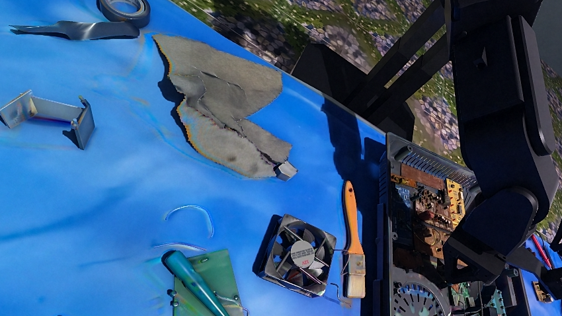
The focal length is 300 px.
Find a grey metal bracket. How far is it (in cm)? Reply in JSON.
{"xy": [84, 129], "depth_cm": 30.4}
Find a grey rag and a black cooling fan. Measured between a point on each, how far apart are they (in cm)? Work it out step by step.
Grey rag: at (217, 134), depth ≈ 37.9 cm
Black cooling fan: at (300, 254), depth ≈ 36.6 cm
Gap across the image ≈ 18.2 cm
Depth gap = 37.9 − 36.6 = 1.3 cm
Total distance = √(gap across the image² + depth gap²) = √(18.2² + 1.3²) = 18.2 cm
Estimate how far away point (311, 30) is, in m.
1.796
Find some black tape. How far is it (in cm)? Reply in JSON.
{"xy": [118, 25], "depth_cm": 38.1}
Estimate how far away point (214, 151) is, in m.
0.382
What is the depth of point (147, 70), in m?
0.392
